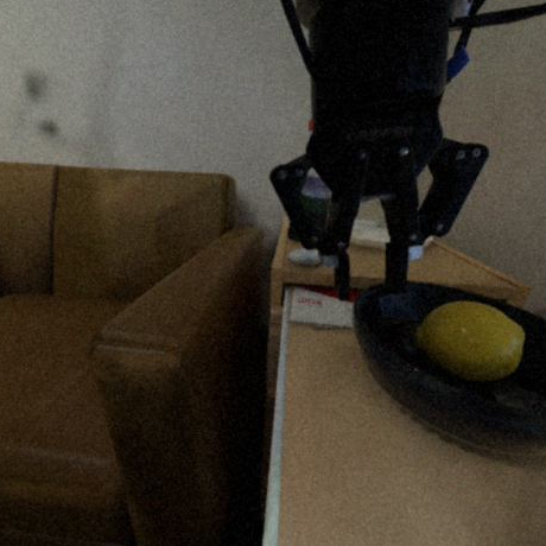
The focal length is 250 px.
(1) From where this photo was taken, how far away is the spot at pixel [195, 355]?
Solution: 32.5 cm
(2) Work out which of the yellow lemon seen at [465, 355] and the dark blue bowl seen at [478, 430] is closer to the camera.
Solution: The dark blue bowl
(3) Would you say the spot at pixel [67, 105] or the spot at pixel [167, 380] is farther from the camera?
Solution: The spot at pixel [67, 105]
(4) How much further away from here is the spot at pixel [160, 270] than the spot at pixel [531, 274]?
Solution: 34.6 cm
